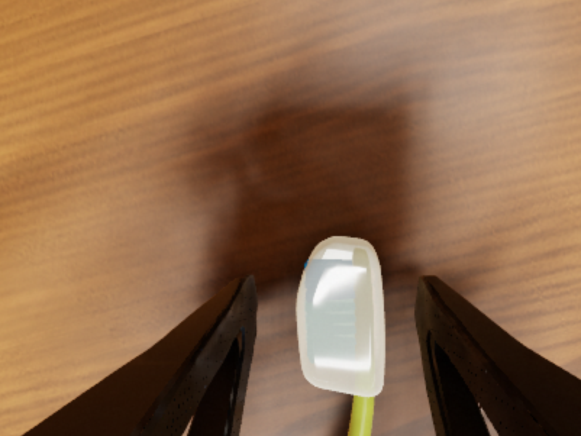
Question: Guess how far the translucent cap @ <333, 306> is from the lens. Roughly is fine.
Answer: approx. 9 centimetres

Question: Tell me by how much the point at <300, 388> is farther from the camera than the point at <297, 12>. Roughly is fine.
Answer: approx. 2 centimetres

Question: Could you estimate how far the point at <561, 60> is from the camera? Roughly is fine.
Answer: approx. 8 centimetres

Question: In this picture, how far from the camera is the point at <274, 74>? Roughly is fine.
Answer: approx. 9 centimetres

